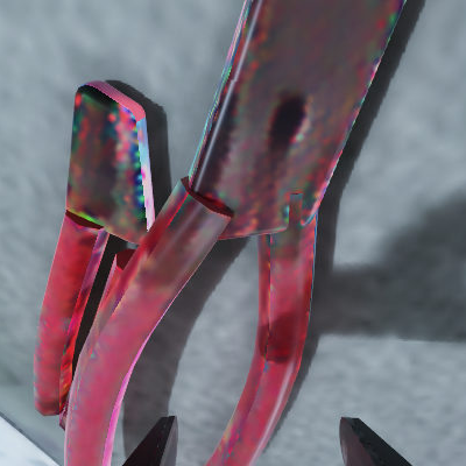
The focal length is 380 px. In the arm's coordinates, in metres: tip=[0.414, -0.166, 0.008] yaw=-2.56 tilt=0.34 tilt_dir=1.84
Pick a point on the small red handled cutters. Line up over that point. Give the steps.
Small red handled cutters: pixel (119, 168)
Where the gripper would land: (263, 335)
Error right in the picture ≈ -0.031 m
Error up in the picture ≈ 0.041 m
Picture right, in the arm's axes = (cos(yaw), sin(yaw)) = (cos(-2.56), sin(-2.56)) = (-0.836, -0.549)
Picture up, in the arm's axes = (-sin(yaw), cos(yaw)) = (0.549, -0.836)
Move = error right · picture right + error up · picture up = -0.031 · (-0.836, -0.549) + 0.041 · (0.549, -0.836) = (0.048, -0.017) m
Target = tip + move = (0.414, -0.166) + (0.048, -0.017) = (0.462, -0.183) m
Distance to move = √(0.048² + (-0.017)²) = 0.051 m
Lined up already (within 0.02 m)? 0.051 ≥ 0.02, so no
